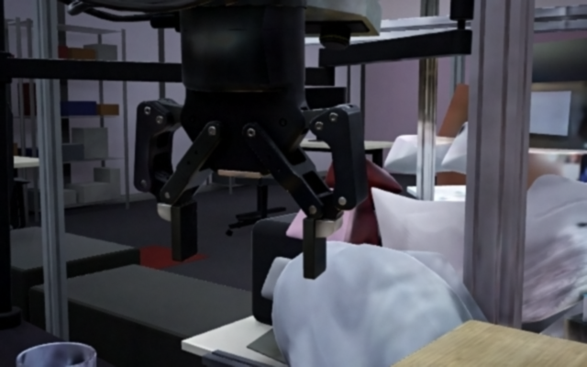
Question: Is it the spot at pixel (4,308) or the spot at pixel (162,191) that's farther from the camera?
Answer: the spot at pixel (4,308)

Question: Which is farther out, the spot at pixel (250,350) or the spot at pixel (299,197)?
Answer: the spot at pixel (250,350)

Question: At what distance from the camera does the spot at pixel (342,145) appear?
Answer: approximately 14.6 inches

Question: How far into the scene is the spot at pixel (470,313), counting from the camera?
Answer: approximately 36.4 inches

